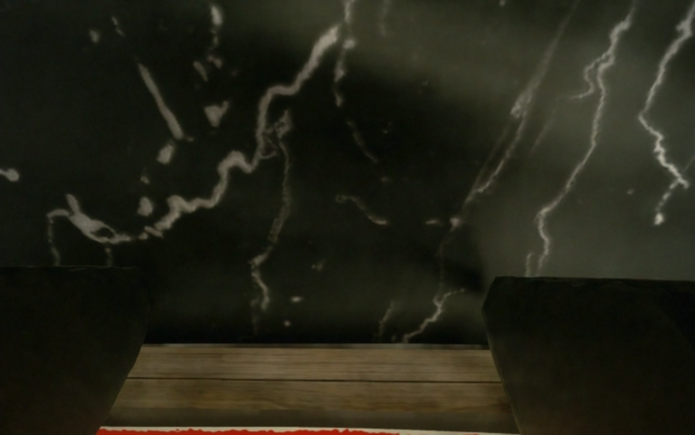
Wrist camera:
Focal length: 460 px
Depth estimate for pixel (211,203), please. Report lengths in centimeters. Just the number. 11.0
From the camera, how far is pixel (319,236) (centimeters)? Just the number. 11.2
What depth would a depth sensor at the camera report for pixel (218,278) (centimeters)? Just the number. 11.6
